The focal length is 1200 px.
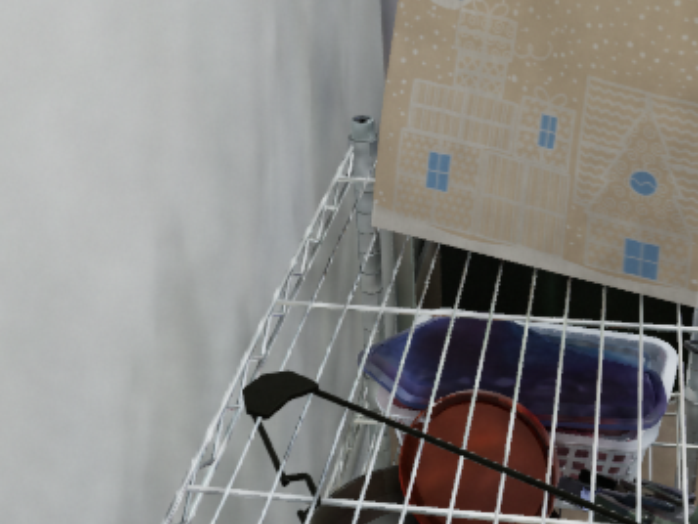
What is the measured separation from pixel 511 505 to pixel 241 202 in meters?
0.472

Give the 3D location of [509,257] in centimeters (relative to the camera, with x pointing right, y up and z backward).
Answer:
(13.9, 0.4, -103.6)

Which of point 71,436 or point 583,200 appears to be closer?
point 71,436

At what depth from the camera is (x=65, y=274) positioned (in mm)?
887

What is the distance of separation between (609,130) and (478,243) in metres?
0.168

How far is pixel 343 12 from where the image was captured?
6.327ft

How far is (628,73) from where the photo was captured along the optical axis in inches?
35.75

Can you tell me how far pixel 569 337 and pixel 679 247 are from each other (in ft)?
1.181

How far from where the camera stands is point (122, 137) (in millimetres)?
996

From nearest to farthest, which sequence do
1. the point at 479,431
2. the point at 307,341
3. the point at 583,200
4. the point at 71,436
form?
the point at 71,436 → the point at 583,200 → the point at 479,431 → the point at 307,341

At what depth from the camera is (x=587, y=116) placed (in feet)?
3.104

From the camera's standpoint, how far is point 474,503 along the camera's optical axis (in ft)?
3.779

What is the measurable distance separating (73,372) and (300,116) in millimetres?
824

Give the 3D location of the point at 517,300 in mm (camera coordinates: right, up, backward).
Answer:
(343, -78, -2442)

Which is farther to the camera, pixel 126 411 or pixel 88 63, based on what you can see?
pixel 126 411

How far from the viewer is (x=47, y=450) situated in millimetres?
862

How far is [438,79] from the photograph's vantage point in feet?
3.372
